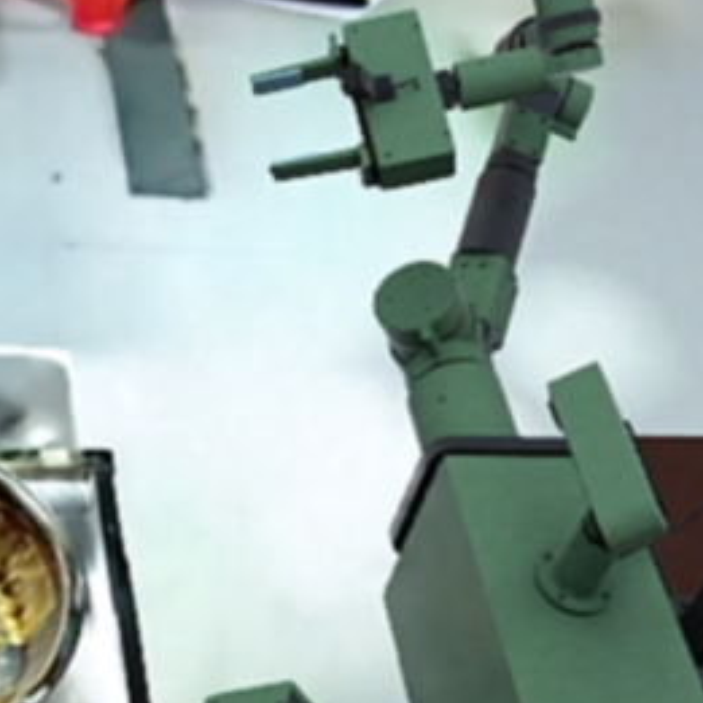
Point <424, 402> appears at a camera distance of 4.7 feet.
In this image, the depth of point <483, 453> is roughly 4.4 feet.
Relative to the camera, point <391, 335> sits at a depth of 4.8 feet.
